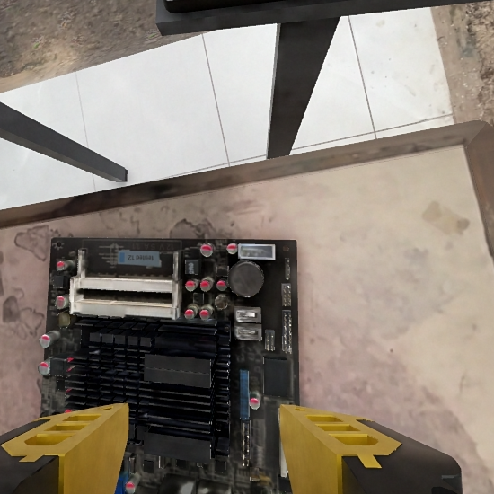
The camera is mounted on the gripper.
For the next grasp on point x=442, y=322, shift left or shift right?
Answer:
Right
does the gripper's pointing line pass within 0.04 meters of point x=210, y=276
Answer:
No
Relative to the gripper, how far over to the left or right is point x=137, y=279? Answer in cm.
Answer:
4.5 centimeters to the left
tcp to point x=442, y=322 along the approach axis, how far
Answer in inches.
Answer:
1.3 inches
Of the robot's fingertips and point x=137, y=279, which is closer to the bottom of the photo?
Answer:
The robot's fingertips
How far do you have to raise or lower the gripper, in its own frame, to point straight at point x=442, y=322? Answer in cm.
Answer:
3.2 centimeters up
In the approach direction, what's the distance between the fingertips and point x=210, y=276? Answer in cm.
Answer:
5.2 centimeters
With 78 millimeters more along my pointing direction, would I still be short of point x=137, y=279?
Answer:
No
